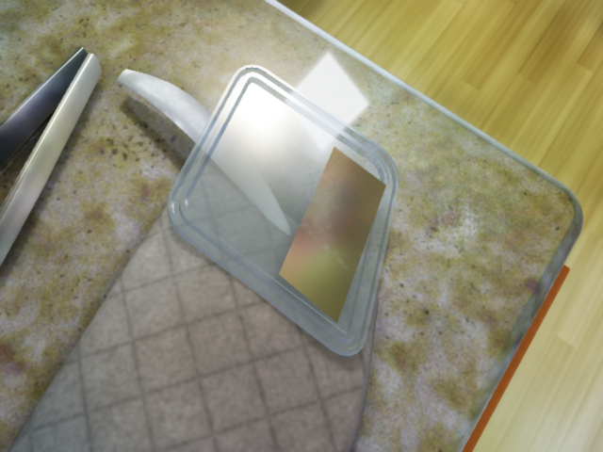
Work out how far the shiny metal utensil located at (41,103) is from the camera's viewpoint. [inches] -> 14.8
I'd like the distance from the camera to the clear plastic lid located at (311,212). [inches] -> 13.7
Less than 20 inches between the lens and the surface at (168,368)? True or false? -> true
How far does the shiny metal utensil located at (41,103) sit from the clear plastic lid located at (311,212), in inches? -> 7.3
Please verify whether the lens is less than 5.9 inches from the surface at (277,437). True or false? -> false
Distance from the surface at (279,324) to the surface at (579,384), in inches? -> 47.0
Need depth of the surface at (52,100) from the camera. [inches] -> 15.1
